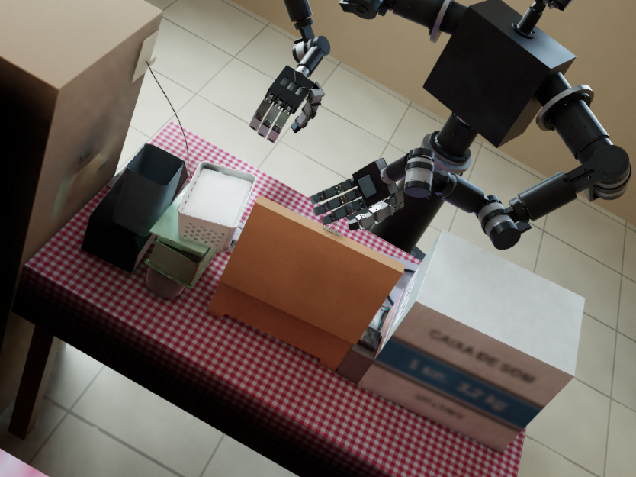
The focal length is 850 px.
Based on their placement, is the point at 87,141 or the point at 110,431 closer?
the point at 87,141

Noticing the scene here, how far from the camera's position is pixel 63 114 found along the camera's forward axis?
1722 millimetres

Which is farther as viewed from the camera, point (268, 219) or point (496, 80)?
point (496, 80)

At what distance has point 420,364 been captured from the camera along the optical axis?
2.01 metres

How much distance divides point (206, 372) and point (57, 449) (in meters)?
0.80

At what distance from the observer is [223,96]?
406.9 centimetres

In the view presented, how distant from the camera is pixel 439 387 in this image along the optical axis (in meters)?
2.04

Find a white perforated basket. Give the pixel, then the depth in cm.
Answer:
[184,223], 191.8 cm

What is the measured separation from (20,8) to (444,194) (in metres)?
1.08

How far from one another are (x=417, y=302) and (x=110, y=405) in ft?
4.04

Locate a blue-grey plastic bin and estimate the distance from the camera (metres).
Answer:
(156, 170), 2.030 metres

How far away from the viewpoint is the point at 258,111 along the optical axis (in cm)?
246.2

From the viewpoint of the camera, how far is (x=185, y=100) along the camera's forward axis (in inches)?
154.92

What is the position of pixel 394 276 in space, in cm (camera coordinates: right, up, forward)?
(16.5, -8.2, 183.5)

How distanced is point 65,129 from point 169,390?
67.5 cm

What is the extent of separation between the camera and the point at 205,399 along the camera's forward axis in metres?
2.02

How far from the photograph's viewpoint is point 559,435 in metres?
3.35

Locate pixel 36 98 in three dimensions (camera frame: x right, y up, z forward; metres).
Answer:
(-0.551, 0.274, 1.665)

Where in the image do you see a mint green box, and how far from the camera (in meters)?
(178, 261), 1.963 meters

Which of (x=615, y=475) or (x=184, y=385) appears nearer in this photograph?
(x=184, y=385)

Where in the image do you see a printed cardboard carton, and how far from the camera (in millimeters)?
[479,378], 1998 millimeters
